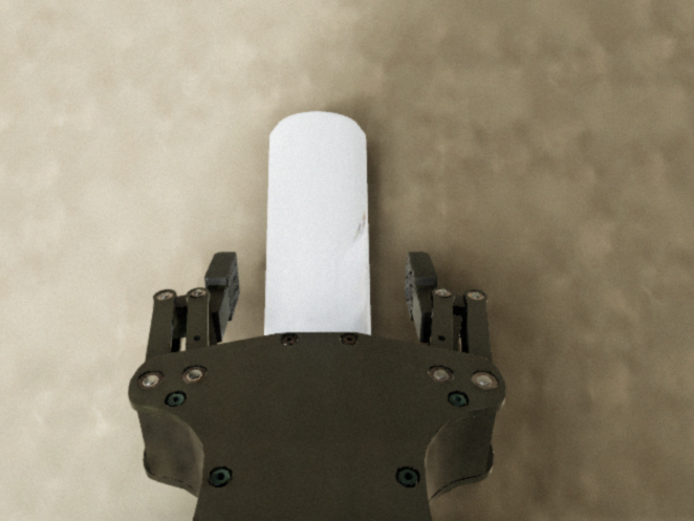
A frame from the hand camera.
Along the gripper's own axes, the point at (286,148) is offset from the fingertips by 1.3 centimeters to the left, 4.2 centimeters up and 2.2 centimeters forward.
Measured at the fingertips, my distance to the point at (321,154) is 4.5 centimeters.
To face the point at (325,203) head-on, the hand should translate 0.1 centimeters to the right and 2.7 centimeters up.
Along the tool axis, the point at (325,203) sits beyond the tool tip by 0.5 centimeters.
